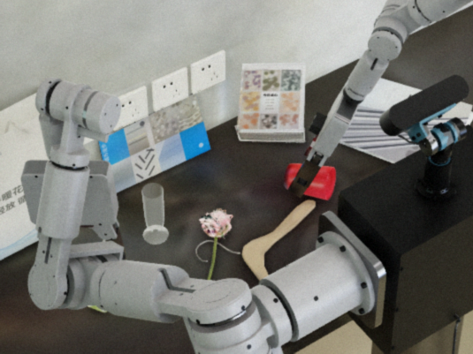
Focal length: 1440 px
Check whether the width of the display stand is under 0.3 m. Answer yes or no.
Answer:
yes
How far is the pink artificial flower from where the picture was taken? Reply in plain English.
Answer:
Approximately 3.0 m.
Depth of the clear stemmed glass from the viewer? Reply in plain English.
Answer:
About 3.0 m from the camera.
